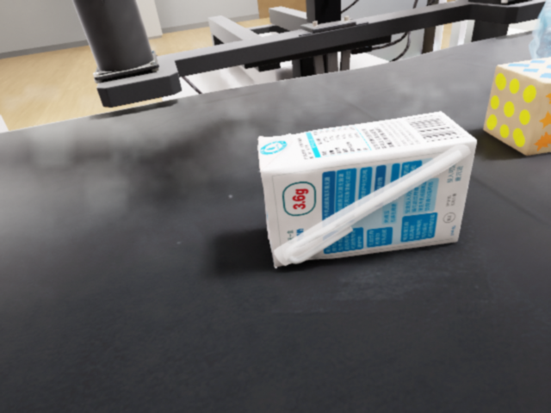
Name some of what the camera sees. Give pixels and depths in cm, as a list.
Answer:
- white milk carton (340, 182): 18.9 cm

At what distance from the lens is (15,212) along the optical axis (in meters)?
0.298

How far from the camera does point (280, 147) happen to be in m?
0.194

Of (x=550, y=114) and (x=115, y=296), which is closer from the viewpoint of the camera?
(x=115, y=296)

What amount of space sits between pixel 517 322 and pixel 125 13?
19.16 inches

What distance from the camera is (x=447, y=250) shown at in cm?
21.3

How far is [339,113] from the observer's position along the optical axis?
1.331ft

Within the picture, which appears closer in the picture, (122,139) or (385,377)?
(385,377)

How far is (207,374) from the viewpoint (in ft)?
0.539

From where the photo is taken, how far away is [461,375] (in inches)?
6.01

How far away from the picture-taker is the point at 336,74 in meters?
0.529

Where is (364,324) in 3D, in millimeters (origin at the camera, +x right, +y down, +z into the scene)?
(42, 55, 178)

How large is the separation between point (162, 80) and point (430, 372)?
0.432m

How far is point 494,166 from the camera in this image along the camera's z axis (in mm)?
283

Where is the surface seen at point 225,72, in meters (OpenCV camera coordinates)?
(-0.135, -0.366, 1.039)

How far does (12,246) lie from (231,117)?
0.814 feet

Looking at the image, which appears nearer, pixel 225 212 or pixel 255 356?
pixel 255 356

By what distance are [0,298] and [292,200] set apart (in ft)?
0.581
